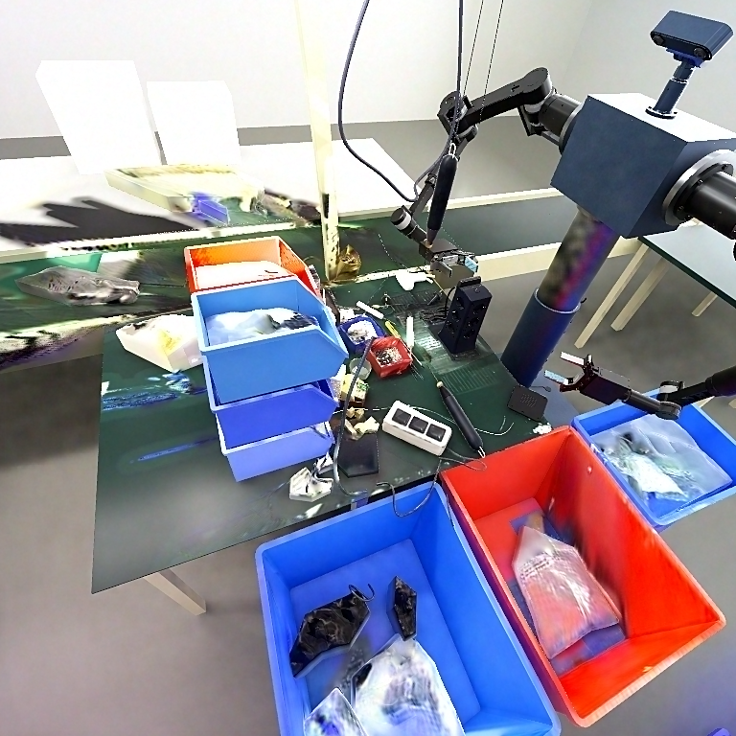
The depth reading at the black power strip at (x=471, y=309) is 1146 mm.
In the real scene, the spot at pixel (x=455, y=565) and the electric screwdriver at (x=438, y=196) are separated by 897 mm, point to point.
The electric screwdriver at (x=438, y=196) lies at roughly 911 mm from the camera.
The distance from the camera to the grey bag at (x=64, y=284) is 1282 mm.
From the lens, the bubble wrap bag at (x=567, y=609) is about 1128 mm away.
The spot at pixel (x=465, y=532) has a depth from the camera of 1070 mm.
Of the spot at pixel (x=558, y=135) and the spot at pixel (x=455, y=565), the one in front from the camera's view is the spot at pixel (x=455, y=565).
